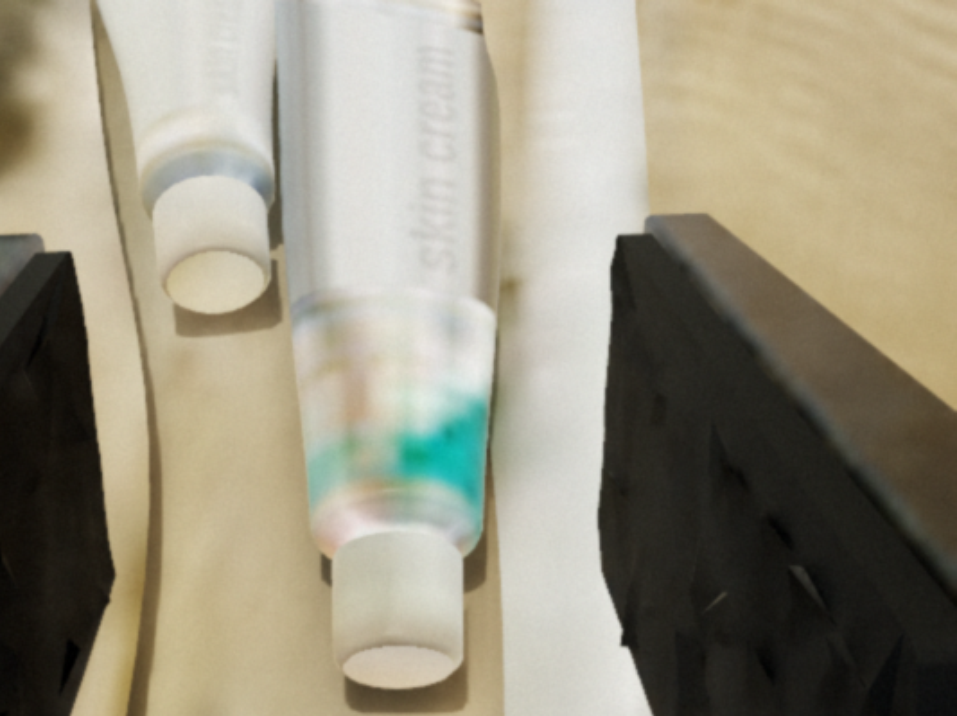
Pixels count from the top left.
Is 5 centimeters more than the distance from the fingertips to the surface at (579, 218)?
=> no
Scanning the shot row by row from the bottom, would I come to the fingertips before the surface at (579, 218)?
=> yes
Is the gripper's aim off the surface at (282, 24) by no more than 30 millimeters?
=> yes
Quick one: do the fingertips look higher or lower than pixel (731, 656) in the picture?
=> higher
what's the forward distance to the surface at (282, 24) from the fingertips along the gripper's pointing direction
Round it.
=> 5 inches
